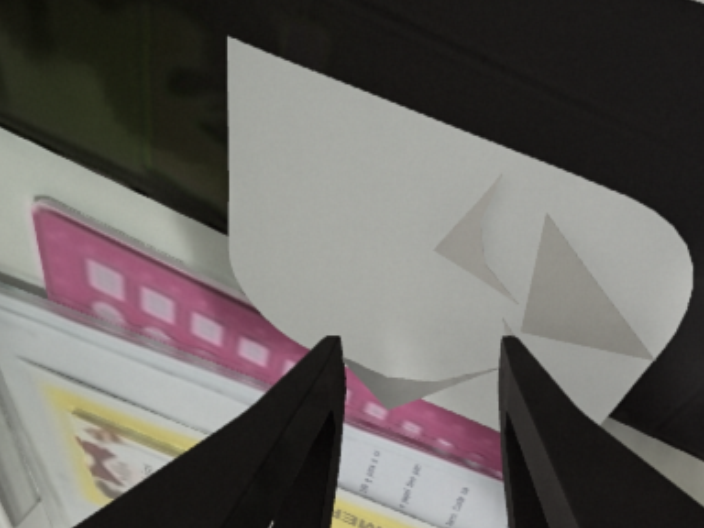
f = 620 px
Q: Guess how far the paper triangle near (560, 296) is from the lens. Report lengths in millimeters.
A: 133 mm
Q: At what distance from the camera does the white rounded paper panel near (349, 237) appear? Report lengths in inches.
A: 5.9 in
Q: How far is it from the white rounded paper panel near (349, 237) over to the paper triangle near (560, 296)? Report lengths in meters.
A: 0.051 m
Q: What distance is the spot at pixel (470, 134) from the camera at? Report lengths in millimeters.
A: 121 mm
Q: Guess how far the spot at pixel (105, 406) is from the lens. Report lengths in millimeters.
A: 250 mm
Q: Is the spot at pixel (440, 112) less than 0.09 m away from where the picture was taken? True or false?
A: false
